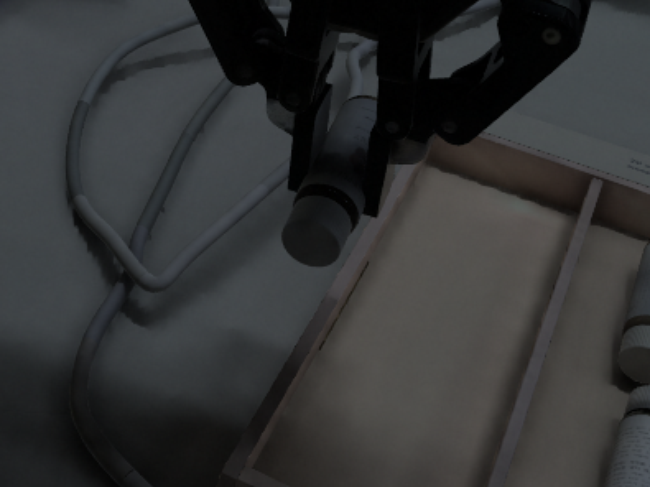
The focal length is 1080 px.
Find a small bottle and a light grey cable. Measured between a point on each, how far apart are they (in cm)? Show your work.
Small bottle: at (326, 232), depth ≈ 35.9 cm
Light grey cable: at (92, 436), depth ≈ 41.8 cm
Gap in the image plane ≈ 12.0 cm
Depth gap = 41.8 − 35.9 = 5.9 cm
Total distance = √(gap in the image plane² + depth gap²) = √(12.0² + 5.9²) = 13.4 cm
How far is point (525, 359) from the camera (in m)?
0.47
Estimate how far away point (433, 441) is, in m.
0.43
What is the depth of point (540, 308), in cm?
49.2
